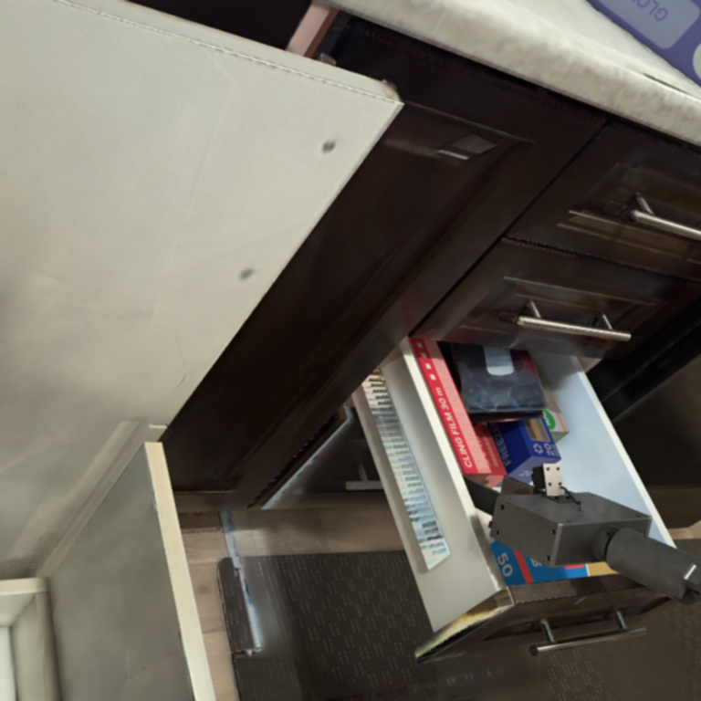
the point at 314,622 camera distance (cm) = 130.7
the point at 167,439 depth (from camera) (cm) = 100.8
the point at 181,526 compared to the kitchen drawer @ 402,417, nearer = kitchen drawer @ 402,417
the point at 236,660 z-depth (cm) = 120.3
the point at 283,626 range from camera (cm) = 127.5
spatial distance the point at 236,660 to the kitchen drawer @ 402,417 (cm) = 46.6
the point at 631,228 depth (from camera) (cm) = 91.3
